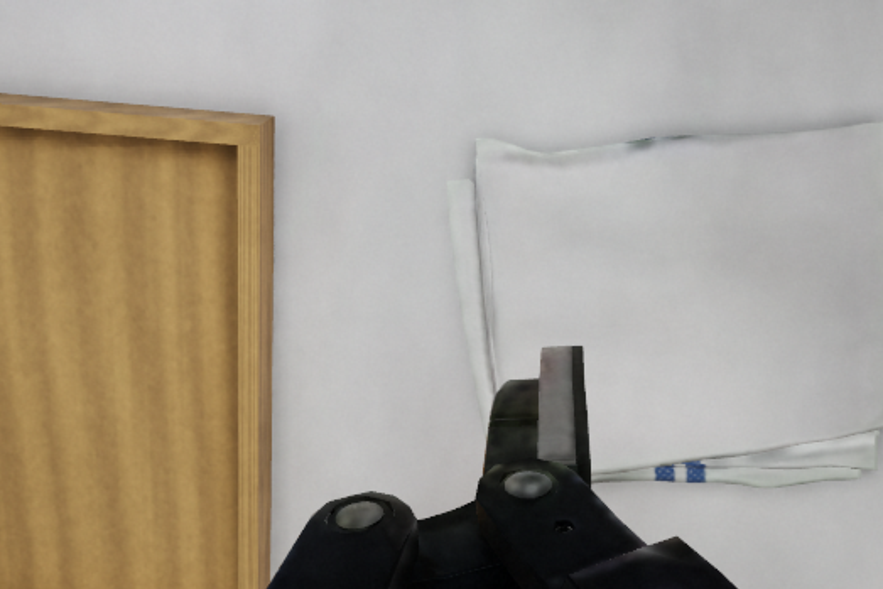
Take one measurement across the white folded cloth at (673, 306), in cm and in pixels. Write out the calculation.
Physical size ≈ 15.0 cm
Edge pixels: (666, 136), (682, 482)
Size in pixels = √((682 - 666)² + (482 - 136)²) = 346 px
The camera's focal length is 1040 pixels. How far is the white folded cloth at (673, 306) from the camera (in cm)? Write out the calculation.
Depth = focal length · physical size / size in pixels = 1040 · 15.0 / 346 = 45.1 cm
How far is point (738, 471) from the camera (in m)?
0.451
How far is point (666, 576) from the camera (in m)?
0.094
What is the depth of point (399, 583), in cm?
10.6
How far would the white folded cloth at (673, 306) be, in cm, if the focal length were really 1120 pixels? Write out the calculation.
Depth = focal length · physical size / size in pixels = 1120 · 15.0 / 346 = 48.6 cm
